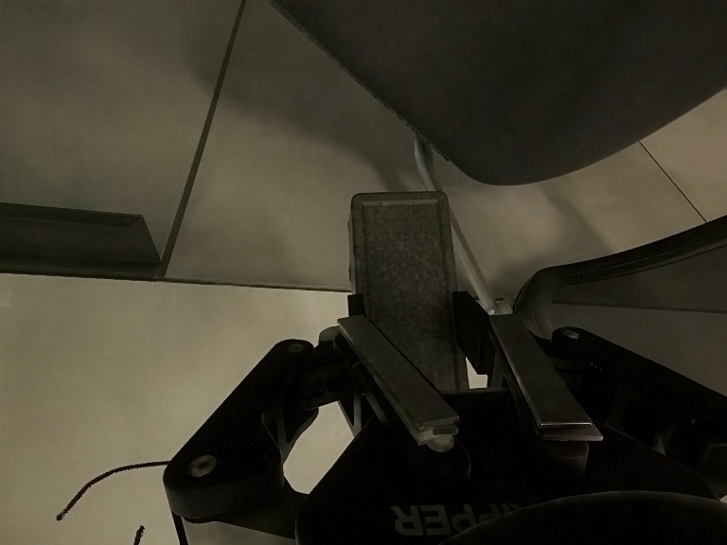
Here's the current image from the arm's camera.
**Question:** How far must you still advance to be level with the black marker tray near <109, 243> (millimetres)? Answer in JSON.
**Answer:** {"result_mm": 212}

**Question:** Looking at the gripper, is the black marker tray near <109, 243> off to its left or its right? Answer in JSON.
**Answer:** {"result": "left"}

